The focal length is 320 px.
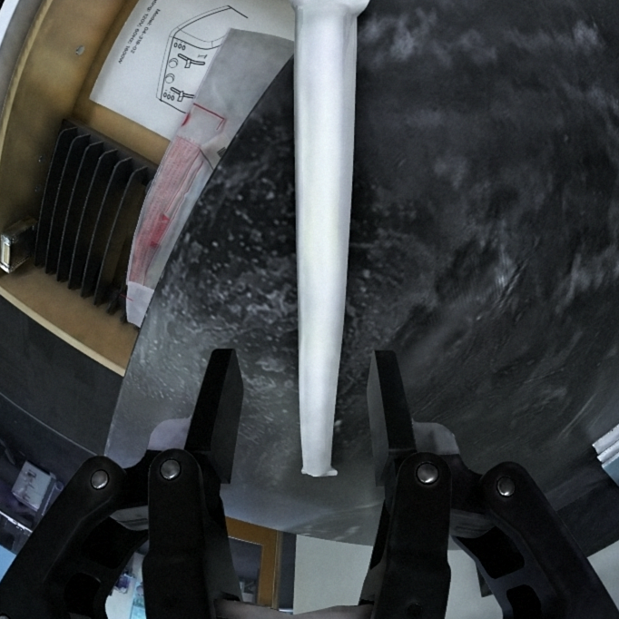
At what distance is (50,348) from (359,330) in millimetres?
1933

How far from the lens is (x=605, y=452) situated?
181 mm

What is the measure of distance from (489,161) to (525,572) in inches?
4.56

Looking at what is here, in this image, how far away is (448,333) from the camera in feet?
0.42

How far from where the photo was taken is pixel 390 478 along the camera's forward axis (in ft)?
0.23

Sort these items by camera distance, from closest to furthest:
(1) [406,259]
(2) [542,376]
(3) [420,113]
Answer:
(3) [420,113]
(1) [406,259]
(2) [542,376]

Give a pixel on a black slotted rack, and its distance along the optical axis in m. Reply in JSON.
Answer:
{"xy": [99, 195], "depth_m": 0.224}

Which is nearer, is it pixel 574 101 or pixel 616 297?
pixel 574 101

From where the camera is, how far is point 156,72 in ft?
0.60

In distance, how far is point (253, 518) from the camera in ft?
0.88

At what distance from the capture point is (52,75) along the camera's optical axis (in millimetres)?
138

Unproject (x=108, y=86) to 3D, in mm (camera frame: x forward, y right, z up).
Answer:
(183, -168, 187)

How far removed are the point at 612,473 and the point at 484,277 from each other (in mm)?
318

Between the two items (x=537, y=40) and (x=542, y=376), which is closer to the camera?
(x=537, y=40)

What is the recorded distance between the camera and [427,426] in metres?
0.07

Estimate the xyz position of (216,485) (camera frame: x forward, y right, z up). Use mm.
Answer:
(73, -25, -46)

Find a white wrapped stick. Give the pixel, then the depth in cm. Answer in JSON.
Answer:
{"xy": [334, 136], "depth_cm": 7.7}

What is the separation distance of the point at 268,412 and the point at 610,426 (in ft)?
0.99

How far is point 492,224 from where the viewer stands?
9.9cm
